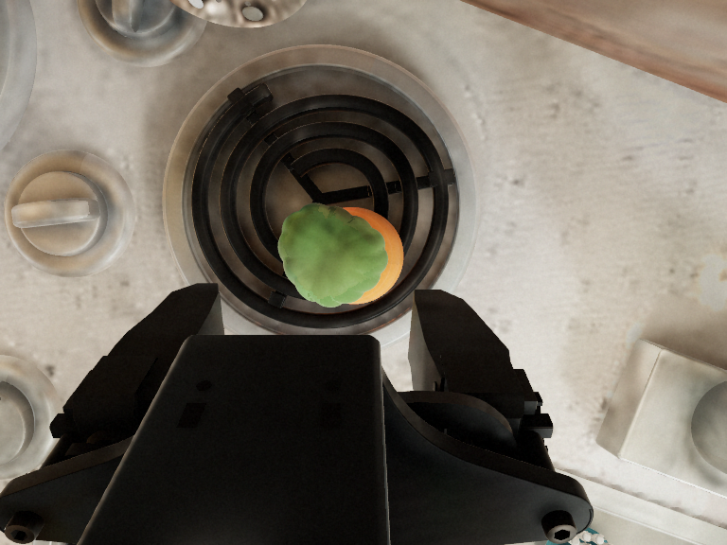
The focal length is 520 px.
pixel (83,528) ↔ the green orange toy seen at (344,261) distance: 3.8in
the hob knob seen at (48,223) → pixel (401,514) length: 7.4in
camera-to-green orange toy seen at (344,261) distance: 6.4in
pixel (401,514) vs the hob knob seen at (48,223) nearer: pixel (401,514)
pixel (78,29) depth (from camera): 8.8in
est. distance pixel (516,498) to pixel (256,389): 2.0in
